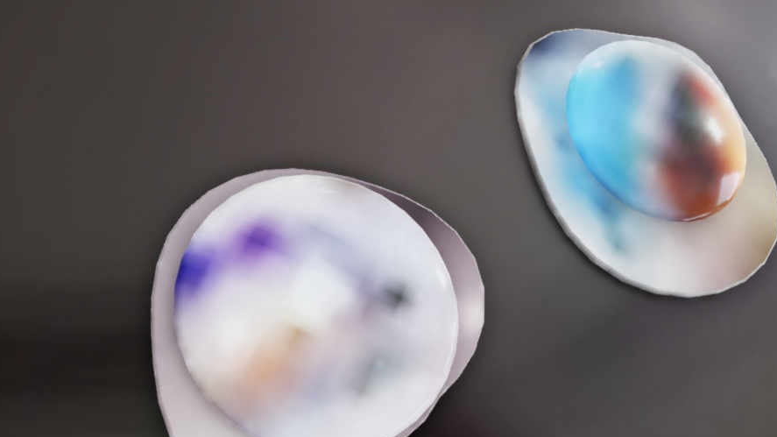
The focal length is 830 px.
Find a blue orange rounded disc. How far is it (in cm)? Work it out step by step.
Location: (668, 186)
Edges: (567, 29), (721, 292)
Size in pixels = √((721 - 567)² + (292 - 29)²) = 305 px
Physical size ≈ 6.7 cm
Depth = focal length · physical size / size in pixels = 830 · 6.7 / 305 = 18.2 cm
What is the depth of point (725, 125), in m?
0.186
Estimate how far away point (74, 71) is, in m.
0.154
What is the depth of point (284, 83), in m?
0.165
